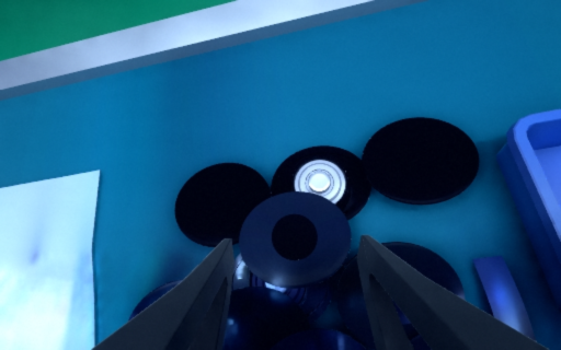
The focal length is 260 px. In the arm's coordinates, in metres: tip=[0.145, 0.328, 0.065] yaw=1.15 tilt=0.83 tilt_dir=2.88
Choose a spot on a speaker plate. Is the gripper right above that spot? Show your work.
Speaker plate: pixel (297, 255)
Going straight down, the gripper lands at: (307, 250)
Gap right in the picture: about -0.007 m
Gap up in the picture: about -0.003 m
Picture right, in the arm's axes = (cos(yaw), sin(yaw)) = (cos(1.15), sin(1.15)) = (0.408, 0.913)
Picture up, in the arm's axes = (-sin(yaw), cos(yaw)) = (-0.913, 0.408)
Move = gap right * picture right + gap up * picture up = -0.007 * (0.408, 0.913) + (-0.003) * (-0.913, 0.408) = (0.000, -0.008) m
New position = tip + move = (0.145, 0.328) + (0.000, -0.008) = (0.145, 0.320) m
Distance to move = sqrt(0.000^2 + (-0.008)^2) = 0.008 m
Lined up (within 0.02 m)? 0.008 < 0.02, so yes
